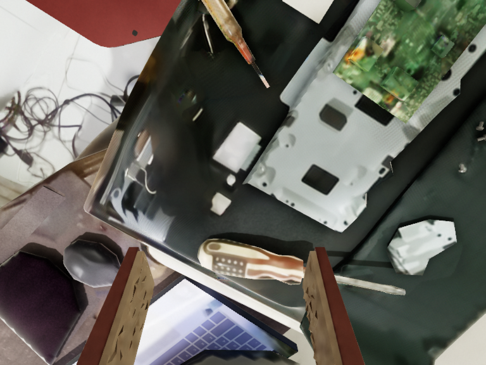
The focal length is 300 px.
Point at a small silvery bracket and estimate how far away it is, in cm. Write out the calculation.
Pixel: (436, 234)
Endpoints: (389, 257), (456, 238)
Size in the image = √((456 − 389)² + (257 − 238)²) = 70 px
Actual size ≈ 6.6 cm
Distance from the camera = focal length × actual size ÷ size in the image = 300 × 6.6 ÷ 70 = 28.3 cm
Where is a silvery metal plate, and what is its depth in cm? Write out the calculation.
Pixel: (346, 145)
Endpoints: (305, 60), (412, 140)
Size in the image = √((412 − 305)² + (140 − 60)²) = 134 px
Actual size ≈ 11.6 cm
Distance from the camera = focal length × actual size ÷ size in the image = 300 × 11.6 ÷ 134 = 26.0 cm
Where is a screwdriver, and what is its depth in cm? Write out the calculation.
Pixel: (249, 265)
Endpoints: (247, 278), (255, 246)
Size in the image = √((255 − 247)² + (278 − 246)²) = 33 px
Actual size ≈ 3.1 cm
Distance from the camera = focal length × actual size ÷ size in the image = 300 × 3.1 ÷ 33 = 28.2 cm
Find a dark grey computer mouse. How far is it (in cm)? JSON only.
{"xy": [87, 255], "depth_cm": 47.4}
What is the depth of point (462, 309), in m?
0.329
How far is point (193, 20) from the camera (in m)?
0.250
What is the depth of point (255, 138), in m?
0.269
